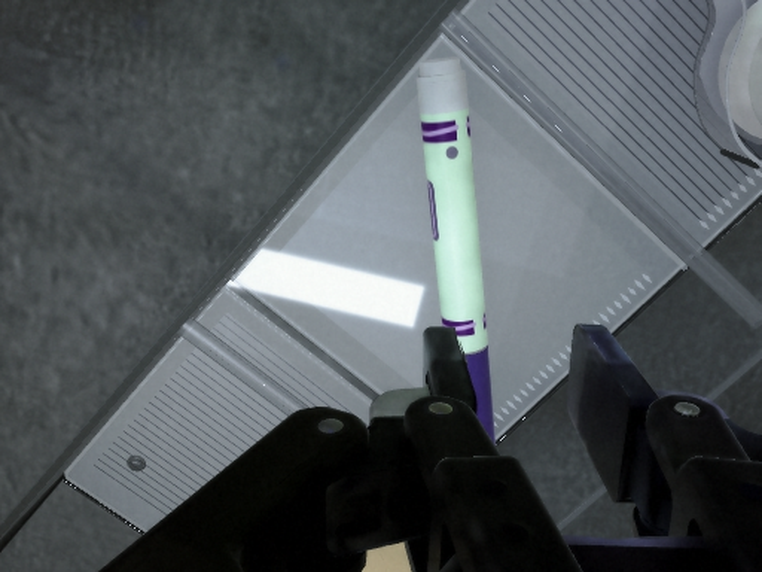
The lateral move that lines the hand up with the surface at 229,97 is seventy-eight millimetres to the left.
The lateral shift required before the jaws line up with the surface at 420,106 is eighteen millimetres to the left.
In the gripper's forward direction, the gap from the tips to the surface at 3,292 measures ninety-four millimetres.
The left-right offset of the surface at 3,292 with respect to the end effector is one hundred sixty-three millimetres to the left.
